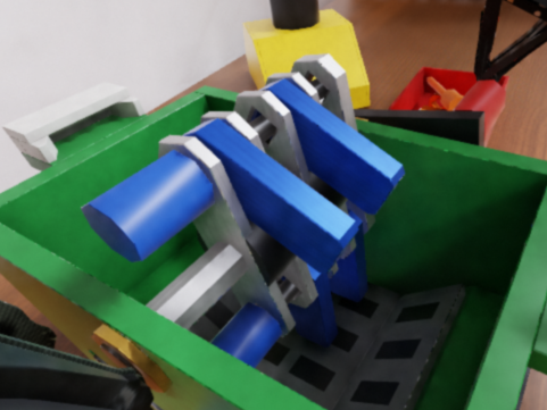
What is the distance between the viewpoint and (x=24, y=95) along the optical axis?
0.388m

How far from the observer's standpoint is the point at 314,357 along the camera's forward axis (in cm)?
17.0

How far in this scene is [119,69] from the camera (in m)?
0.454

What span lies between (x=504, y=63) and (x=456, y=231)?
215 mm

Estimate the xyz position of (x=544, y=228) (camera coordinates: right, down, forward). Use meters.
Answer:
(0.074, 0.007, 0.091)

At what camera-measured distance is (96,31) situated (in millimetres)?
428

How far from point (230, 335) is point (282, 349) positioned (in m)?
0.063

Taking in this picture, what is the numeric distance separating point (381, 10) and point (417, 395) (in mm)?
721

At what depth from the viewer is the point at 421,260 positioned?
16.6 centimetres

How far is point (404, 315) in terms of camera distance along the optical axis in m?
0.167

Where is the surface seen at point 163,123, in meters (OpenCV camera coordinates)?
(-0.043, -0.033, 0.185)

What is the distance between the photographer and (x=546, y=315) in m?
0.072

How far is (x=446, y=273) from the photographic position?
0.524 ft

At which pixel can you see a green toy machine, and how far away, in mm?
(86, 147), 173 mm
